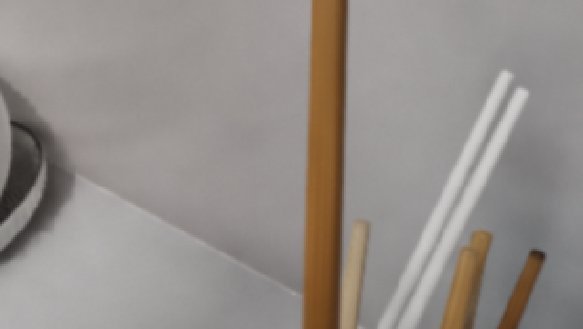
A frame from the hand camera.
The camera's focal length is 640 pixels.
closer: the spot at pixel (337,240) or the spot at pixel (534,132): the spot at pixel (337,240)
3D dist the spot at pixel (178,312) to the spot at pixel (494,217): 0.236 meters
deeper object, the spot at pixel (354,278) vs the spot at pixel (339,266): the spot at pixel (354,278)
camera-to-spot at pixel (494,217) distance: 0.260 meters
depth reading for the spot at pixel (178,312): 0.422 meters
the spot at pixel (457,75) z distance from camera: 0.228 meters
